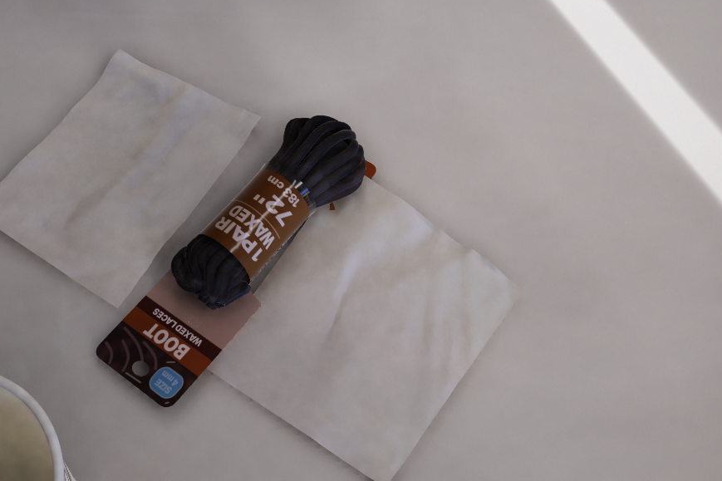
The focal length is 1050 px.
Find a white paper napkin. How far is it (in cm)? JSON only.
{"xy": [363, 355], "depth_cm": 44.7}
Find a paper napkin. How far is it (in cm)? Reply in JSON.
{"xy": [138, 187], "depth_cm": 50.7}
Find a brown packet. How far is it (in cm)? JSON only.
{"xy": [162, 322], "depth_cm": 46.8}
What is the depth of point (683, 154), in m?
0.482
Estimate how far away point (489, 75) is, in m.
0.519
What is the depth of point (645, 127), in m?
0.492
